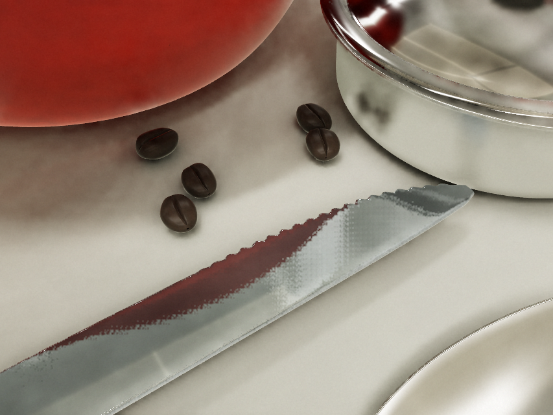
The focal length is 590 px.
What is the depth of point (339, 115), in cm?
15.8
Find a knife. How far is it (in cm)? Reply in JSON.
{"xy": [350, 232], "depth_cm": 11.2}
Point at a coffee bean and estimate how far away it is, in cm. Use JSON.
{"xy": [152, 141], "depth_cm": 14.0}
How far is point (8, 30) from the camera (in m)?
0.100
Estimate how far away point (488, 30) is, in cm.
12.6
